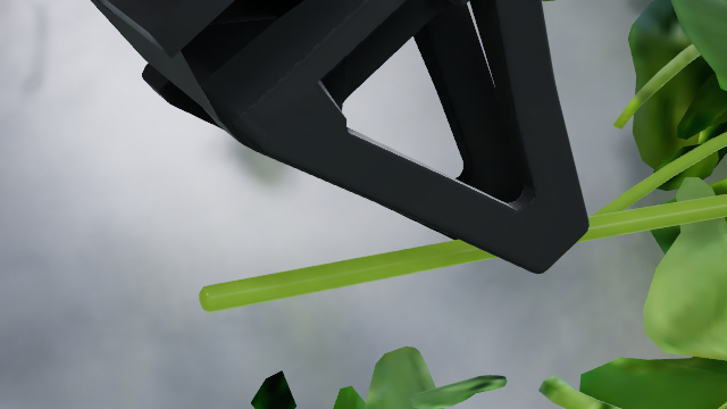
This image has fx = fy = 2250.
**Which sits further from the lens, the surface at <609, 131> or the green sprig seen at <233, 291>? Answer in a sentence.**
For the green sprig seen at <233, 291> versus the surface at <609, 131>, the deeper object is the surface at <609, 131>.

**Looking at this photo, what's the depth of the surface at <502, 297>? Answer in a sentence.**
The distance from the camera to the surface at <502, 297> is 25.1 inches.

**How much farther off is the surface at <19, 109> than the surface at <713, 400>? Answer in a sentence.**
The surface at <19, 109> sits deeper in the scene than the surface at <713, 400>, by 7.8 inches.

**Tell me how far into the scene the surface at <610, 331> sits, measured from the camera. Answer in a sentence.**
Seen from the camera, the surface at <610, 331> lies at a depth of 24.9 inches.

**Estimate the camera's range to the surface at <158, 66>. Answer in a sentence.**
The camera is separated from the surface at <158, 66> by 17.3 inches.

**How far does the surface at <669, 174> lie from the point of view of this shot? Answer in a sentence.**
As far as I can tell, the surface at <669, 174> is 18.9 inches from the camera.

